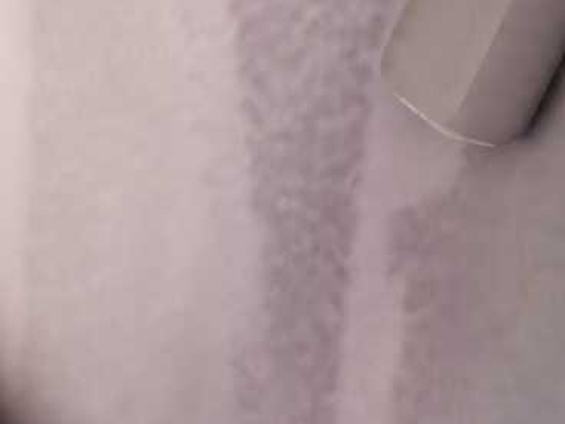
Prompt: Compute the depth of point [60, 65] in camera coordinates. Tell me briefly.
Response: The depth at point [60, 65] is 29.7 in.

Prompt: Point [432, 404] to point [479, 82], how far? Tell me briefly.
Response: The Euclidean distance from point [432, 404] to point [479, 82] measures 2.1 in.

Prompt: distance from camera to point [432, 404]? Tell me briefly.
Response: In camera coordinates, point [432, 404] has a depth of 26.3 in.

Prompt: From the camera, how far is point [238, 241]? Answer in a sentence.
Response: Relative to the camera, point [238, 241] sits at a depth of 27.9 in.

Prompt: What's the distance to point [137, 397] from the camera position? Answer in a sentence.
Response: From where the picture was taken, point [137, 397] is about 28.4 in away.

Prompt: distance camera point [347, 6]
Answer in a sentence.
Response: From where the picture was taken, point [347, 6] is about 27.6 in away.

Prompt: Is the camera more than 20 in away from point [464, 360]?
Response: yes

Prompt: i need the depth for point [479, 82]
Tell me briefly.
Response: Point [479, 82] has a depth from the camera of 25.6 in.

